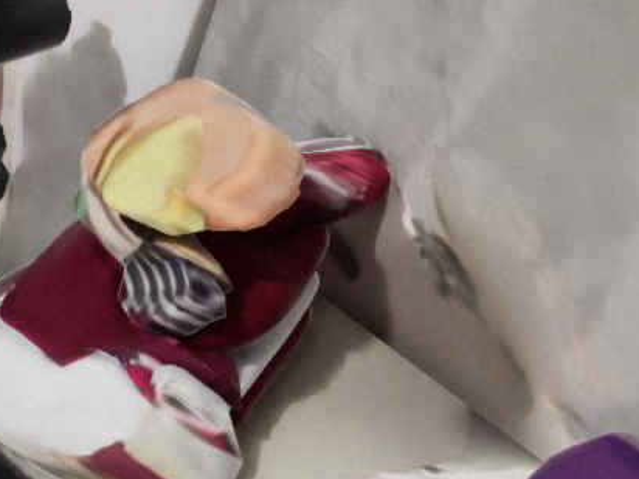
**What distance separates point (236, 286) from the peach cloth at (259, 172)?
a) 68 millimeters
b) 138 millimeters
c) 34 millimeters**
a) 68 millimeters

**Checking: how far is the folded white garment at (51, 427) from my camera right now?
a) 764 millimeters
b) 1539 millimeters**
a) 764 millimeters

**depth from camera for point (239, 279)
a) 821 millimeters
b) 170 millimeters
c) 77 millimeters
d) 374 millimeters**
a) 821 millimeters

